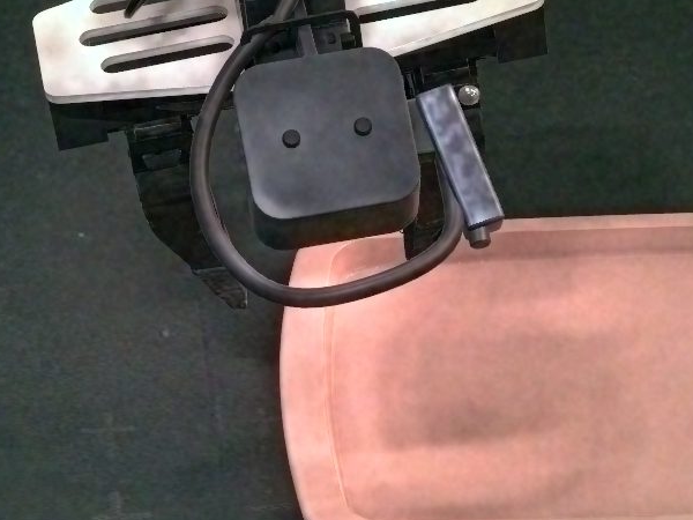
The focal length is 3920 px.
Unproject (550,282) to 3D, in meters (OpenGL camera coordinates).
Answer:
(0.068, -0.008, -1.315)

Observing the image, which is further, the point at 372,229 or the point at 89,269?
the point at 89,269

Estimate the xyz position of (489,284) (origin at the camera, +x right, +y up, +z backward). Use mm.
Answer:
(48, -8, -1314)

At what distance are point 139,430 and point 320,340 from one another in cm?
6.7

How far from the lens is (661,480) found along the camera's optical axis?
1.244 metres

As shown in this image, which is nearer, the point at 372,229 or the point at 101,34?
the point at 372,229

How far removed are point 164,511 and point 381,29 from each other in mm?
186

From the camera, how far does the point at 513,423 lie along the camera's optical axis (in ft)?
4.146

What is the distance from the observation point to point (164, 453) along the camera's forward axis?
126.0 centimetres

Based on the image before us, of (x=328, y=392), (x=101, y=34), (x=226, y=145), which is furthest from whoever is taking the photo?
(x=226, y=145)

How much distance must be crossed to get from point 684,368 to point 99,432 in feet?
0.629

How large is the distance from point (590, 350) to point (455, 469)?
2.81 inches

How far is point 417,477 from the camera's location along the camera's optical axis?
124.6 centimetres

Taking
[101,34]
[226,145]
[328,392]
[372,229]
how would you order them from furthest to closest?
[226,145]
[328,392]
[101,34]
[372,229]

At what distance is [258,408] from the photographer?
1275mm

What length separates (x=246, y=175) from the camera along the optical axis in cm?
107.9

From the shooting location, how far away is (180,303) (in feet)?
4.310

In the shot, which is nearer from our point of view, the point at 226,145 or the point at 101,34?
the point at 101,34

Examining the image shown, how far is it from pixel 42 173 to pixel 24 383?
0.106m

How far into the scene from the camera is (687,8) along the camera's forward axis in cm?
142.9

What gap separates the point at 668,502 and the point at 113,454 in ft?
0.585

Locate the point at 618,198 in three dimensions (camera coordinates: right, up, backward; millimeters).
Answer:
(93, 21, -1351)

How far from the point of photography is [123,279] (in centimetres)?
132.3
